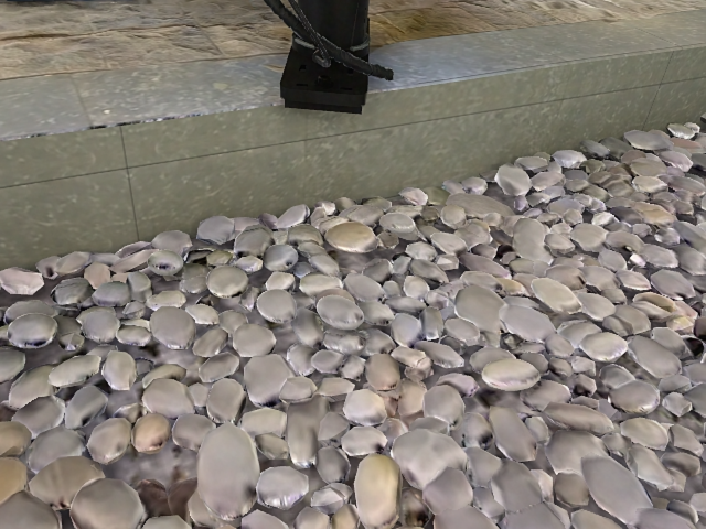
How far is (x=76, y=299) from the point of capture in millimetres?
478

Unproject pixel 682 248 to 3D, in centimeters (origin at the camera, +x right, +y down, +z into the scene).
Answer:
(30.0, -1.5, 58.0)

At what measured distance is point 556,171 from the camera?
2.233 ft

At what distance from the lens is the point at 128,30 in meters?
0.613

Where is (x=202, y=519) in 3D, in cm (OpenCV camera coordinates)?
(-8.5, 14.5, 36.1)

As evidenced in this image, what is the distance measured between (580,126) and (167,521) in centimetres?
59.3

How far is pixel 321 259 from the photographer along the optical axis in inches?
20.55

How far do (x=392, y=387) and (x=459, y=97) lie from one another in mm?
308

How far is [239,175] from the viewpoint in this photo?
1.796ft

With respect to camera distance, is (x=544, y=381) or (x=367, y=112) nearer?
(x=544, y=381)

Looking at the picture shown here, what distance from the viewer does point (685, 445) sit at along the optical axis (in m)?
0.403

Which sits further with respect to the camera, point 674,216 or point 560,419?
point 674,216

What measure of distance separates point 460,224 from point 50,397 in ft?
1.220

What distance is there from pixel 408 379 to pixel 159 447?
0.563ft

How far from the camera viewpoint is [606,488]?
14.79 inches

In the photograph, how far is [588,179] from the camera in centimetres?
67.3

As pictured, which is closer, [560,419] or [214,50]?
[560,419]

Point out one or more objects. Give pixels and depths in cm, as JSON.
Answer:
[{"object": "pebble", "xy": [329, 310], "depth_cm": 46.1}]
